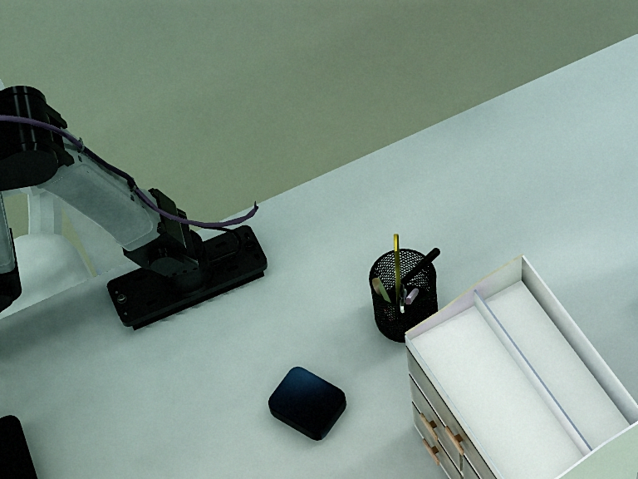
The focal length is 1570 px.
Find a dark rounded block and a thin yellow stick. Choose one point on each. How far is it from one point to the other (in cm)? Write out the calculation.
Dark rounded block: at (306, 397), depth ~ 188.2 cm
Thin yellow stick: at (396, 256), depth ~ 189.8 cm
Offset in the image plane ~ 20.1 cm
Depth offset = 189.8 - 188.2 = 1.6 cm
Straight-line distance = sqrt(offset in the image plane**2 + depth offset**2) = sqrt(20.1**2 + 1.6**2) = 20.2 cm
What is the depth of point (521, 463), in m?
1.618
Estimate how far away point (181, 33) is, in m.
3.196
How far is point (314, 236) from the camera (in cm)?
204.0
